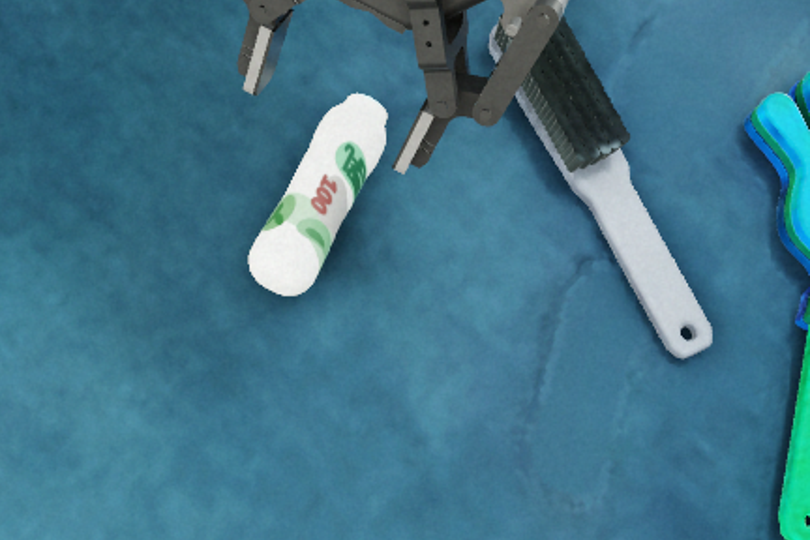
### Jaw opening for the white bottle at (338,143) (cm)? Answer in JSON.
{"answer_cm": 3.3}

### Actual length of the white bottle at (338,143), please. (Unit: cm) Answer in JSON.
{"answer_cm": 11.2}

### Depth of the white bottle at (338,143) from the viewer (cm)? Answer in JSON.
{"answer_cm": 47.4}

